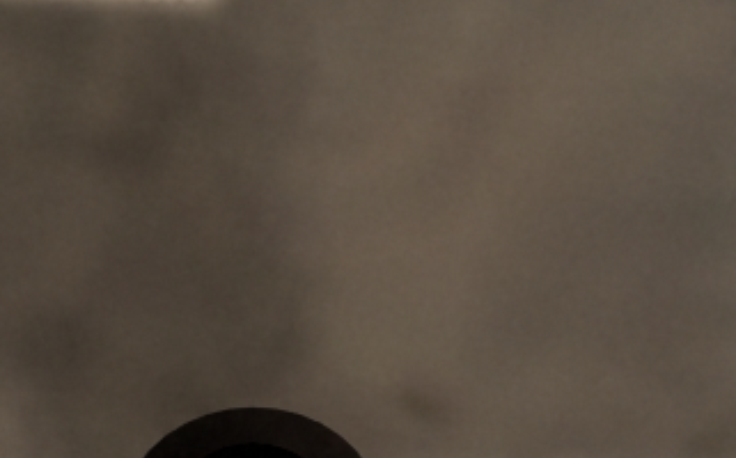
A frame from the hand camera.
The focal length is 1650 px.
### What's the distance from my viewpoint to point (656, 273)? Report lengths in cm. Round it. Number only.
10

### What's the camera's distance to point (306, 378)? Report lengths in cm. Round it. Number only.
11

### Estimate the distance from the camera to point (615, 33). Report lengths in cm. Round it. Number only.
9

### Find the depth of point (507, 145). Report lengths in cm. Round it. Number only.
9

### how far between point (615, 33) and point (507, 145)
Report lengths in cm. Round it. Number only.
1

